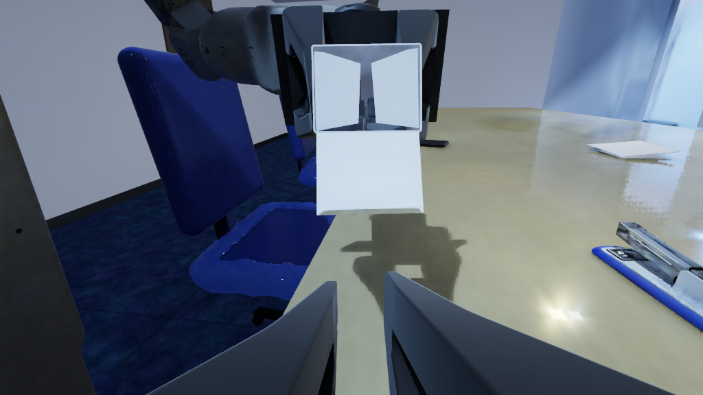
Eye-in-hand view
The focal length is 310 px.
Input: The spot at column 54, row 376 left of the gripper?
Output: Yes
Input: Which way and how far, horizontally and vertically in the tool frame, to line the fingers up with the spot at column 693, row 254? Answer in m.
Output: Right: 0.324 meters; down: 0.091 meters
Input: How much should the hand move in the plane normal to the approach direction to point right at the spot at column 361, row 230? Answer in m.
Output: Right: 0.009 meters; down: 0.092 meters
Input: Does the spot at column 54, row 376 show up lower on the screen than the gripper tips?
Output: Yes
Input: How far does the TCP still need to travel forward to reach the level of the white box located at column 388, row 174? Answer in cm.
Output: 1.7 centimeters
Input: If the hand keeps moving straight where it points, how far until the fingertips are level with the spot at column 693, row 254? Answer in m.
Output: 0.199 meters
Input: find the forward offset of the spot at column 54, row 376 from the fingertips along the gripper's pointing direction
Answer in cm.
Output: 15.0 centimeters
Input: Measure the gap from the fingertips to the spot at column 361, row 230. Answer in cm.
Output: 27.5 centimeters
